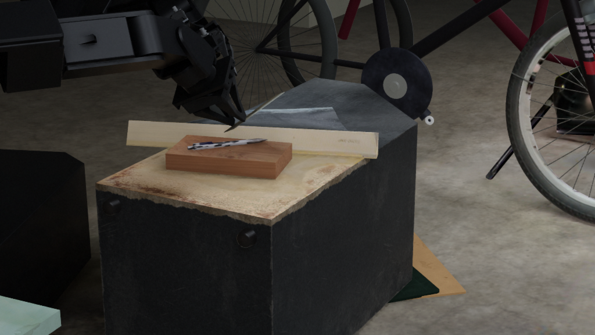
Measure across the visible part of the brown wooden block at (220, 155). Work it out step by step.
True size ≈ 20.8 cm
Edges: (167, 151), (289, 161)
Apparent size = √((289 - 167)² + (161 - 151)²) = 122 px
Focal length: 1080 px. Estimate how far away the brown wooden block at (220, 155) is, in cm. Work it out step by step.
Depth = focal length · true size / apparent size = 1080 · 20.8 / 122 = 184.1 cm
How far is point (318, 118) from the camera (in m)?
2.11
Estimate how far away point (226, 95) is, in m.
1.64
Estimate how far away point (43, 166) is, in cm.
214.8
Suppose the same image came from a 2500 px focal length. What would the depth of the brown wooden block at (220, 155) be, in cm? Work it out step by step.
Depth = focal length · true size / apparent size = 2500 · 20.8 / 122 = 426.2 cm
